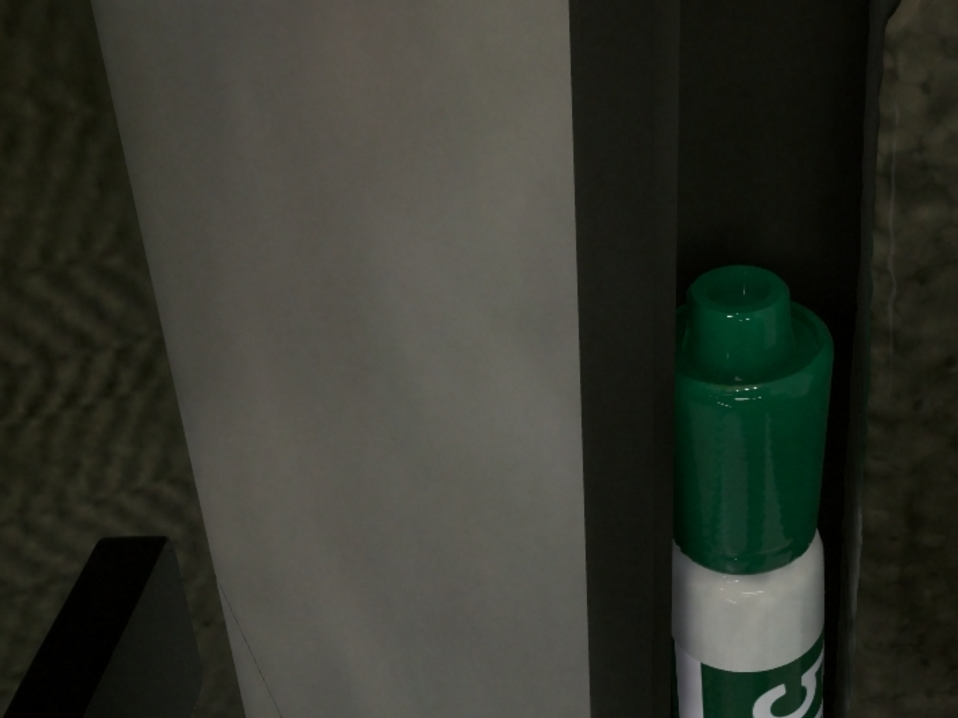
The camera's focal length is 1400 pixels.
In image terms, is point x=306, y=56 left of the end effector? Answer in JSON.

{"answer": true}

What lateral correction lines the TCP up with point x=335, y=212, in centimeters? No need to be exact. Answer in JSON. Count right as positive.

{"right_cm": -11}

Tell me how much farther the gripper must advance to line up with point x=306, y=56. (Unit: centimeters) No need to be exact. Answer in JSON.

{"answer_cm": 36}

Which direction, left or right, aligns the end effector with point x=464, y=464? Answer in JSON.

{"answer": "left"}

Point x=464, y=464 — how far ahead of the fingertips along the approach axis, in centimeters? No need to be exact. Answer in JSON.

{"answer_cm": 25}

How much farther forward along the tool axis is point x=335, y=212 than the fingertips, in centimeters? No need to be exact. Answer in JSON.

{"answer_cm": 35}

